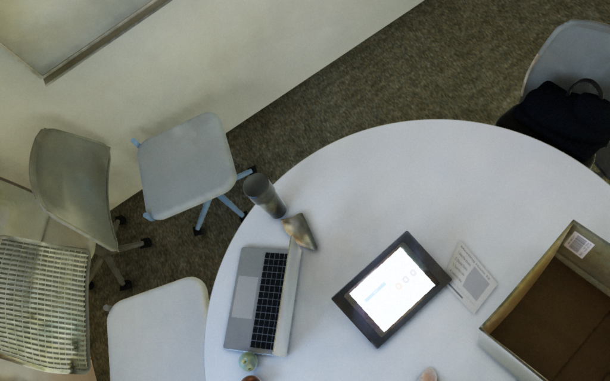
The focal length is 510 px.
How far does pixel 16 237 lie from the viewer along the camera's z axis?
1931 mm

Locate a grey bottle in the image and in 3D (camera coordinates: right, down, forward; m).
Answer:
(254, 184), at (-0.159, -0.020, 1.582)

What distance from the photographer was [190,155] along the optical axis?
7.655 feet

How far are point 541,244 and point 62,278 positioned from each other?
1.812 m

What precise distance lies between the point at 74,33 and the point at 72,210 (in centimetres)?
70.4

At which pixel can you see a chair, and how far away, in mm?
(54,300), 2025 mm

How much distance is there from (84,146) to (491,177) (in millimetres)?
1752

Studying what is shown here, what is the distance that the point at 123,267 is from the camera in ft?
8.874

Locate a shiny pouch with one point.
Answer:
(307,240)

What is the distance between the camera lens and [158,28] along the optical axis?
7.133ft

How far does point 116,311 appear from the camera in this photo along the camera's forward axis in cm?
208.6

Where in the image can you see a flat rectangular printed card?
(475, 279)

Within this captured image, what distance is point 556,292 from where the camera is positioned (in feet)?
4.607

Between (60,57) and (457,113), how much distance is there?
182.0cm

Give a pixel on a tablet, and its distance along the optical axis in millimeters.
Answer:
(382, 283), 1478 millimeters

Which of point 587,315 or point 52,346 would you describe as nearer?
point 587,315

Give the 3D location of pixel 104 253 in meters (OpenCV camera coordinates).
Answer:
(-1.031, 0.323, 2.608)

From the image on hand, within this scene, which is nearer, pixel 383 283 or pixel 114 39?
pixel 383 283

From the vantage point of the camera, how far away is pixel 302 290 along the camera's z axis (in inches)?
63.88

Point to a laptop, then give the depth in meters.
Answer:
(270, 308), 1.613 meters

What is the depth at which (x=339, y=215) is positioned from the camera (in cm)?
169.3

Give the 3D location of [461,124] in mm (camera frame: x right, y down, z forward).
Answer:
(527, -221, 1703)

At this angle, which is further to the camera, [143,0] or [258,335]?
[143,0]
